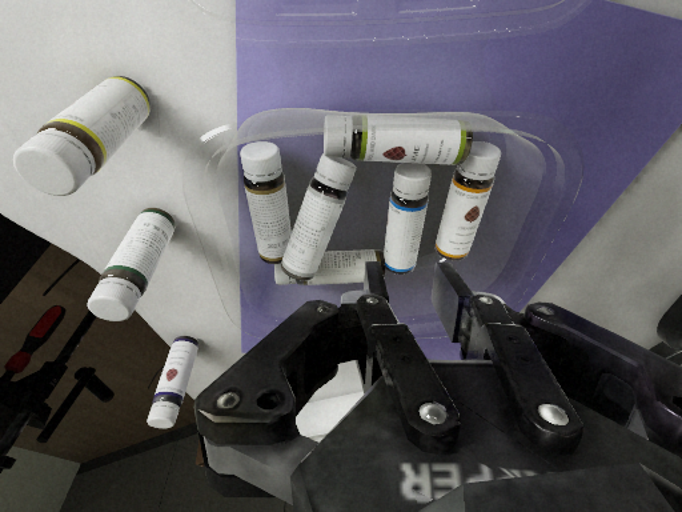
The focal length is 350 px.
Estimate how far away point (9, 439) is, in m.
0.42
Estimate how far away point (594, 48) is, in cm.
17.9
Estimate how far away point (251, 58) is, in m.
0.17
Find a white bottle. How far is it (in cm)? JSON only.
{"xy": [410, 234], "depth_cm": 22.4}
